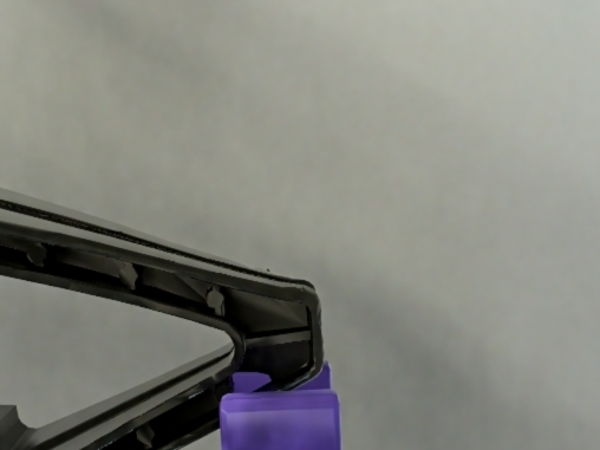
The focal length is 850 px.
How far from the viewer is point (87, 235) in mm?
130

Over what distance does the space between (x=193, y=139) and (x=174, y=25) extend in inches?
1.22

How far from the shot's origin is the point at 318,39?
207mm

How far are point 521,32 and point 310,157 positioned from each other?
0.194 feet

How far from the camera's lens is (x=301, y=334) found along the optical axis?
135 mm

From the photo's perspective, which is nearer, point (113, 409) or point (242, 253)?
point (113, 409)

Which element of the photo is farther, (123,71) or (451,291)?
(123,71)

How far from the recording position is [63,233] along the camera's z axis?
12.5 cm

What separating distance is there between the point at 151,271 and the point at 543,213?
9.2 cm

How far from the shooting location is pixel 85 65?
245 mm

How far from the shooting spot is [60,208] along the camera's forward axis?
149 millimetres

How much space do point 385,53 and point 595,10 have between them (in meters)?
0.047

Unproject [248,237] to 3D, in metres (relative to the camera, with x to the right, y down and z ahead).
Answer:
(-0.014, 0.003, 0.226)

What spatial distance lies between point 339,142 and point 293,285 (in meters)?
0.078

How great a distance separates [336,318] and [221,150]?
0.176 feet

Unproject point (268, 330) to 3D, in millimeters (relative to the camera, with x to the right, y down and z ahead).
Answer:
(-5, 17, 137)

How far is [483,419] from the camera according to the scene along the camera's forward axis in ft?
0.656

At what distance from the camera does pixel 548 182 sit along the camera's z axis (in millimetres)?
184

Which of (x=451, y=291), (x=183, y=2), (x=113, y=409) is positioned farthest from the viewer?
(x=183, y=2)

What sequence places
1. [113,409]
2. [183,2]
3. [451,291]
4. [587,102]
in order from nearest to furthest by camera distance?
[113,409]
[587,102]
[451,291]
[183,2]

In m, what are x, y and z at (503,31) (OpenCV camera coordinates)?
(0.044, -0.042, 0.184)

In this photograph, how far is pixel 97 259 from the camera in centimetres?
13.4
